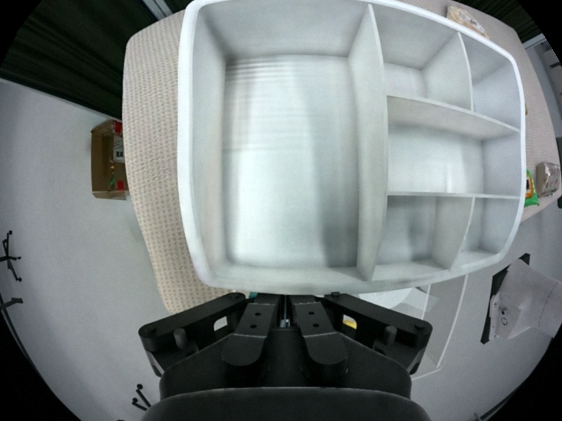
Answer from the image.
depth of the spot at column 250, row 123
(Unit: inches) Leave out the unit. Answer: 4.9
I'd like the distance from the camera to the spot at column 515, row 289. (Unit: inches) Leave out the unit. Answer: 10.2
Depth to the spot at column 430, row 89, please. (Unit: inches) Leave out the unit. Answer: 4.4
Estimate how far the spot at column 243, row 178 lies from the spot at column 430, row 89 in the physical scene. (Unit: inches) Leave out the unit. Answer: 5.6
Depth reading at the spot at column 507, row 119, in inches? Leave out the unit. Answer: 3.4
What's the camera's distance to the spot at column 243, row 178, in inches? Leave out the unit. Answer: 5.0
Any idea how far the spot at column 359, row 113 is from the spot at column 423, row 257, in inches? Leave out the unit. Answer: 4.1
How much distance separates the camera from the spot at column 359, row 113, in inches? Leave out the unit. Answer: 4.5
